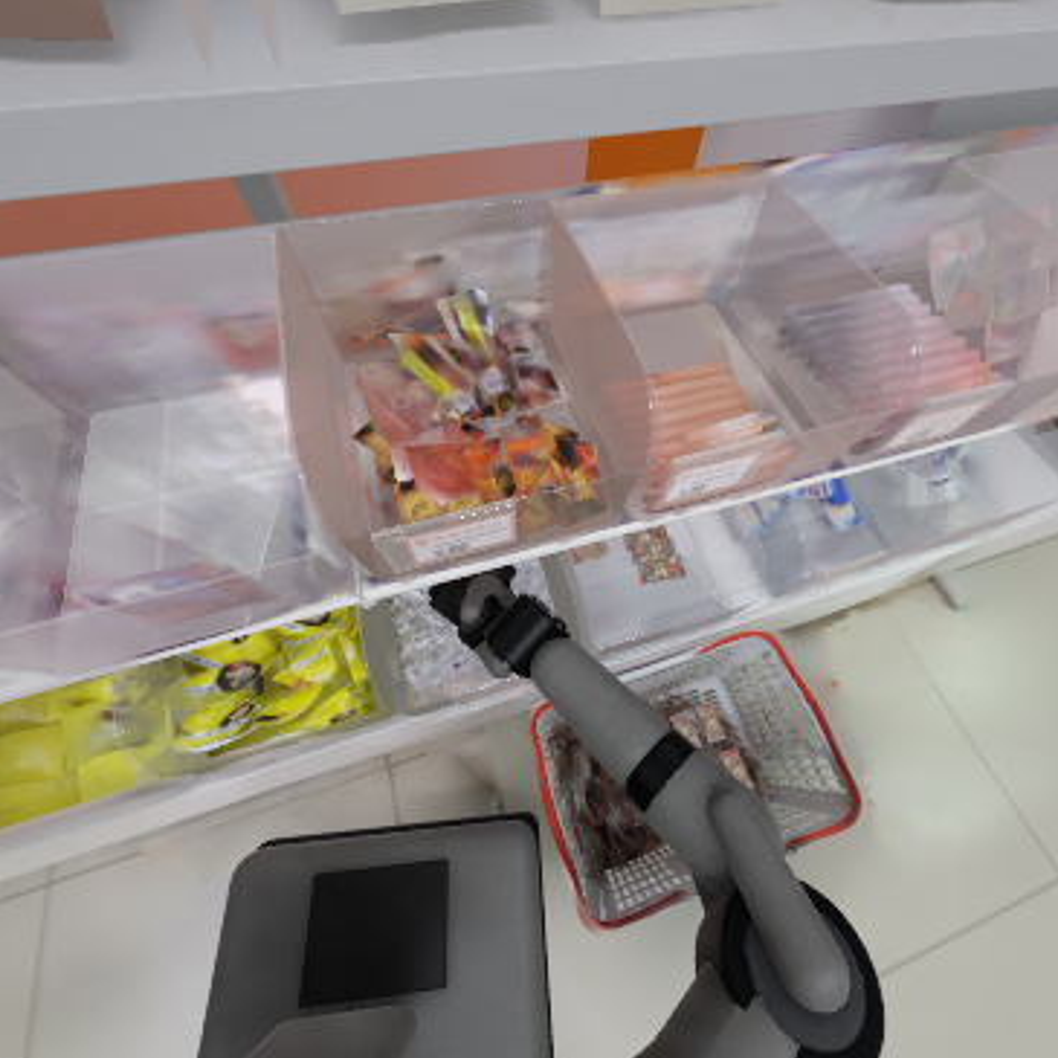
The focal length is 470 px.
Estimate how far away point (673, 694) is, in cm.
103.5
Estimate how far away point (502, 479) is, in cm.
44.9
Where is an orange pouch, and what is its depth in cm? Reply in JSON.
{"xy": [526, 447], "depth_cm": 43.9}
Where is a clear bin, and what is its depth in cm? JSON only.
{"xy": [966, 250], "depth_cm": 54.3}
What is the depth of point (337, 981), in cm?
65.6
